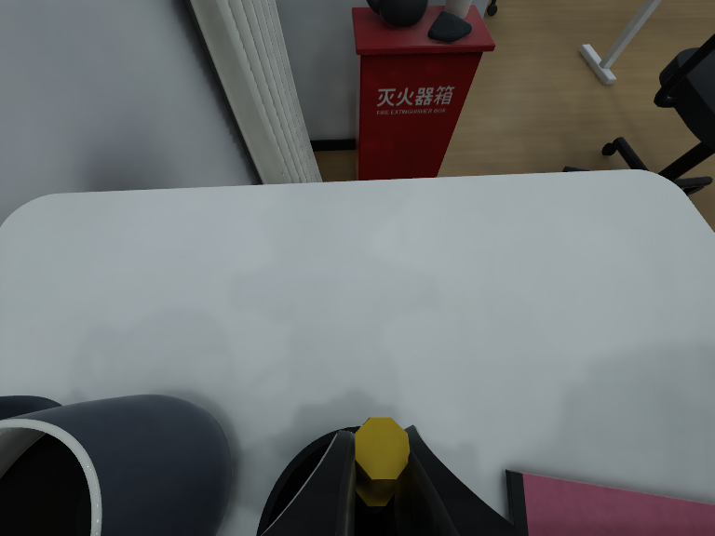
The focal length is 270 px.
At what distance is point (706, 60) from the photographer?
80.7cm

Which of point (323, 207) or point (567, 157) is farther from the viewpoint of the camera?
point (567, 157)

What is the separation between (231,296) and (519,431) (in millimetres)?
209

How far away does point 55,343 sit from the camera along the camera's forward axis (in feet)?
0.600

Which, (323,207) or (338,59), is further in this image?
(338,59)

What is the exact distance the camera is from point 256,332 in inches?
7.37

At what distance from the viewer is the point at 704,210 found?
1166 millimetres

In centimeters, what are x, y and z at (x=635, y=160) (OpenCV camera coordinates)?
(117.5, -45.5, 113.7)

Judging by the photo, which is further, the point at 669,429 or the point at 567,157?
the point at 567,157

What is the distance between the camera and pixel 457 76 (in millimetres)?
741

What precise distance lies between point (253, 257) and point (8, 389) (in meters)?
0.169

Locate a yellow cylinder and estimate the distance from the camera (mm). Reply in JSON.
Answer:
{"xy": [391, 444], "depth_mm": 69}

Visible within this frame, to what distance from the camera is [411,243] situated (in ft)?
0.719

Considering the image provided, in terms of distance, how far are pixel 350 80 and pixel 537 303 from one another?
3.688 feet

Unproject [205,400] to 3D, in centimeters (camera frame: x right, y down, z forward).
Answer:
(-9.6, 8.3, 16.9)

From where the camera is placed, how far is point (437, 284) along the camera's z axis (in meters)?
0.204

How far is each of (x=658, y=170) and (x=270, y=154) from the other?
1.742m

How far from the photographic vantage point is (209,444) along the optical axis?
0.130m
